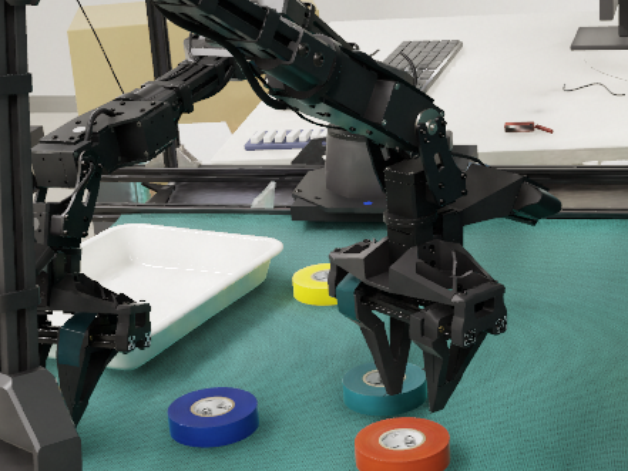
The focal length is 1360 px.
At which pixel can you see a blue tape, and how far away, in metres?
(228, 407), 1.153 metres

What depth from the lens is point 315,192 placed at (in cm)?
163.8

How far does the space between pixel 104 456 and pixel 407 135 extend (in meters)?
0.387

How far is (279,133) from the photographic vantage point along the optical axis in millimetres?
2044

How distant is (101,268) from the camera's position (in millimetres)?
1506

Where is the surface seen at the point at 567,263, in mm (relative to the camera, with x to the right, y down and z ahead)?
(271, 30, 1448)

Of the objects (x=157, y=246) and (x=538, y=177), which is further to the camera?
(x=538, y=177)

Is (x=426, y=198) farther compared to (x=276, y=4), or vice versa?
(x=276, y=4)

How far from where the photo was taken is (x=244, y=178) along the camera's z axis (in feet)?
6.002

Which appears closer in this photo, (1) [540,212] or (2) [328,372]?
(1) [540,212]

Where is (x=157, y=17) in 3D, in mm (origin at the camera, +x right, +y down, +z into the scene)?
(-204, -284, 1786)

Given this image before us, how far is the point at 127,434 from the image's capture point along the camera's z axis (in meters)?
1.147

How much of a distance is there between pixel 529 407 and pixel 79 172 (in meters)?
0.417

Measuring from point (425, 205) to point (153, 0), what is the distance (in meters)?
0.263

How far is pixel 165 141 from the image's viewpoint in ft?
3.797

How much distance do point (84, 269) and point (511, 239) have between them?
475 millimetres

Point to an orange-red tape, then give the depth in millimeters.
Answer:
(417, 441), 1073 millimeters

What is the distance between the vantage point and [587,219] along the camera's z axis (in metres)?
1.556

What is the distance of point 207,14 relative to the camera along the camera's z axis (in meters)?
0.794
